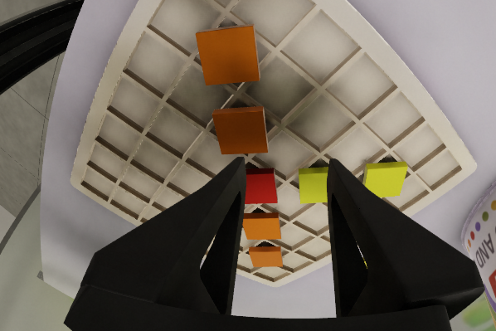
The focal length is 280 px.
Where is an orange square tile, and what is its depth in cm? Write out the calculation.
Position in the image: (234, 139)
Endpoints: (216, 132), (266, 129)
Span in the image = sqrt((266 - 216)^2 + (132 - 129)^2) = 50 px
True span: about 2.6 cm
Depth = focal length * true span / span in the image = 280 * 2.6 / 50 = 14.6 cm
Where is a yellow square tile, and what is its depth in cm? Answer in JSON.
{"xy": [383, 176], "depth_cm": 15.8}
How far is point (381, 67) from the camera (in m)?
0.124
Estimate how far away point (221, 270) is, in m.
0.090
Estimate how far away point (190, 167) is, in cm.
16.2
